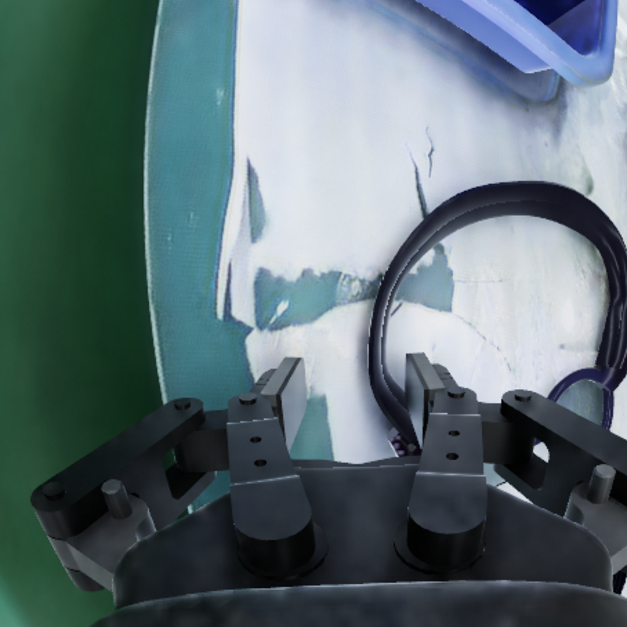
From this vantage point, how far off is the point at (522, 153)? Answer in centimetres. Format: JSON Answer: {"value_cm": 17.1}
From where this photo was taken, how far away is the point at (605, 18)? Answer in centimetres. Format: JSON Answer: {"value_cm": 12.4}
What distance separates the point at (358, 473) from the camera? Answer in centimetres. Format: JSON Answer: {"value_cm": 7.9}
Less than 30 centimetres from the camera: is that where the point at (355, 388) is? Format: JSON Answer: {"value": true}
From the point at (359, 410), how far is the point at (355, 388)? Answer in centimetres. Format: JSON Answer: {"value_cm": 1.0}
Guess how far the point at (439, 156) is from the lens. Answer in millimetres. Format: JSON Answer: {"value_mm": 164}
